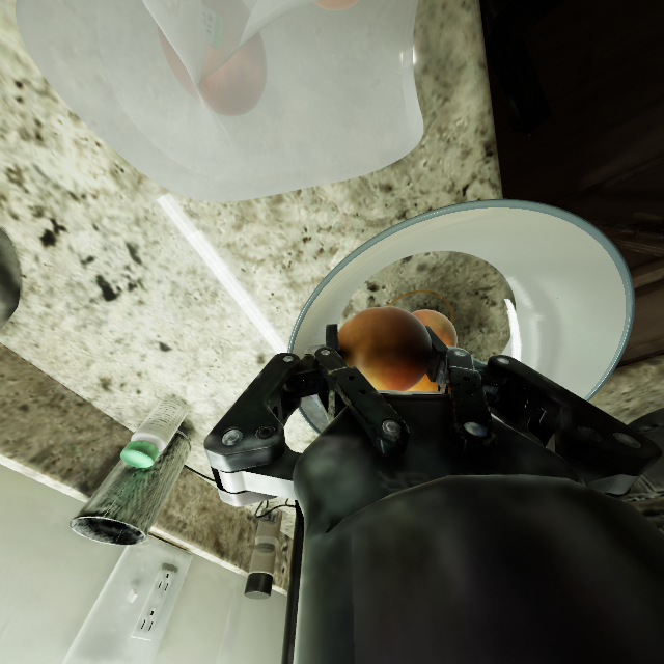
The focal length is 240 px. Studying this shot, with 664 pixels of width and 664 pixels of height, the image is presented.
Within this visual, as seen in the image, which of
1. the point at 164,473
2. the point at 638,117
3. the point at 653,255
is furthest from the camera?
the point at 638,117

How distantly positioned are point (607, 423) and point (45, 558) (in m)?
0.57

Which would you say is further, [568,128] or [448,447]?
[568,128]

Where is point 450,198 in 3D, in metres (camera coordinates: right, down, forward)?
(0.115, -0.129, 0.234)

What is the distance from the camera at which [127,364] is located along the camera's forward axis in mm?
350

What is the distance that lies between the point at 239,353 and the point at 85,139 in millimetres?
251

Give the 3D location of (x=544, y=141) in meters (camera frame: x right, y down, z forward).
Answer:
(0.813, -0.730, 0.924)

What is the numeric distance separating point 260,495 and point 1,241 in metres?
0.40

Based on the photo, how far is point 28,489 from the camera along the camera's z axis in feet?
1.04

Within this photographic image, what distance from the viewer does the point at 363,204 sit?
23.8 cm

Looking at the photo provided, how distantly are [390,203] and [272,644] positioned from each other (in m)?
0.88

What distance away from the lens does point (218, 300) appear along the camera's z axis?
0.965ft

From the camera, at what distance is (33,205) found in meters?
0.24

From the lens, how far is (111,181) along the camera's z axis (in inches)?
9.05

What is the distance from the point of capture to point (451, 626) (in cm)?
2.7

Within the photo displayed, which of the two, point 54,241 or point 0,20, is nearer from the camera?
point 0,20

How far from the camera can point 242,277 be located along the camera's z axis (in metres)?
0.28
